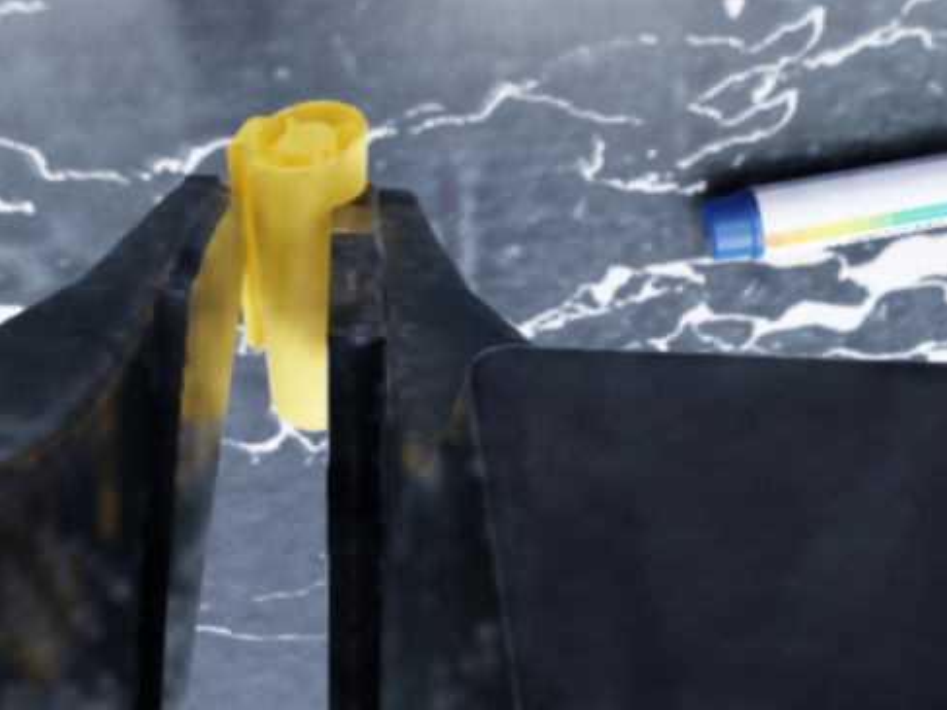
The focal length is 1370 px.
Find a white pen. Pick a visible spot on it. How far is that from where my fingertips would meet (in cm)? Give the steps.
Where the fingertips would meet: at (301, 159), depth ≈ 14.0 cm
White pen: at (860, 213), depth ≈ 19.5 cm
Forward = object depth - fingertip depth = 19.5 - 14.0 = 5.5 cm
Right of the fingertips ≈ 7.7 cm
Down from the fingertips ≈ 0.1 cm
Distance = √(forward² + right² + down²) = √(5.5² + 7.7² + 0.1²) = 9.5 cm
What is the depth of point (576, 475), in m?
0.034
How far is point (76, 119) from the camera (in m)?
0.188
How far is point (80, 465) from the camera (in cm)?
8.3
